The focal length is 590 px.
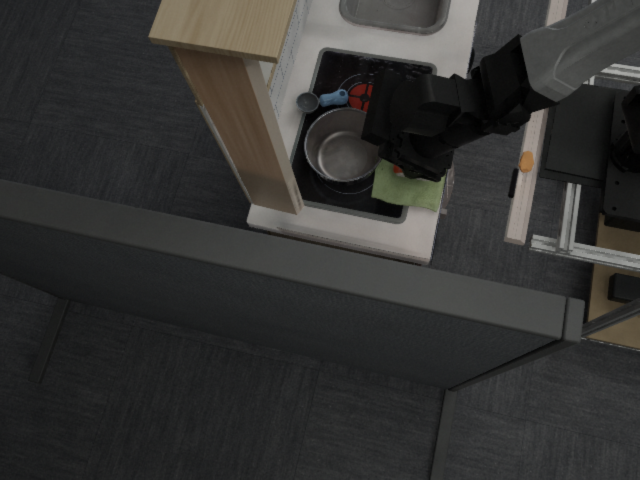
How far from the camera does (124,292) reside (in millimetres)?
1081

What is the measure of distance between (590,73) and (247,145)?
0.378m

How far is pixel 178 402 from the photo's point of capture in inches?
57.46

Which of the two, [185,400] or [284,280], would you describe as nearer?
[284,280]

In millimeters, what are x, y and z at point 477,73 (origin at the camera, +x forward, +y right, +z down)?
(679, 181, -192)

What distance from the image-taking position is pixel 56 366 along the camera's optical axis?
4.959 ft

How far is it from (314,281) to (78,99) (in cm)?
142.2

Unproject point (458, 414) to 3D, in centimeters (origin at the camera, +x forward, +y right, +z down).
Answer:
(139.8, 32.9, 41.4)

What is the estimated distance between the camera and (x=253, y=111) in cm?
60.6

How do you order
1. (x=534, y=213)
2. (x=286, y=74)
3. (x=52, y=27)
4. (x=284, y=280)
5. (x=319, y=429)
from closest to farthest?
(x=284, y=280) < (x=286, y=74) < (x=319, y=429) < (x=534, y=213) < (x=52, y=27)

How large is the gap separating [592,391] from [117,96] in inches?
59.34

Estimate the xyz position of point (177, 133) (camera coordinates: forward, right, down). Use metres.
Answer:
(1.686, -0.408, -0.305)

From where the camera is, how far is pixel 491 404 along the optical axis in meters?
1.399

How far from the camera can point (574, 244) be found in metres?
0.868

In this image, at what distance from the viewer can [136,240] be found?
63.4cm

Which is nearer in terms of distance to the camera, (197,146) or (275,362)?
(275,362)

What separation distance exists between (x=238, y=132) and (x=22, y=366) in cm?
117.1

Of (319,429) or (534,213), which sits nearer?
(319,429)

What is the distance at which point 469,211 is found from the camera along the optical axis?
1.547 m

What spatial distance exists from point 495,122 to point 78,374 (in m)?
1.269

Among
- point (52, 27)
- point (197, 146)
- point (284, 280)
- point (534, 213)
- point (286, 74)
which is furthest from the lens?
point (52, 27)

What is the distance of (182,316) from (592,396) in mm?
965

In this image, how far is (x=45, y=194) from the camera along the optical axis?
659 millimetres
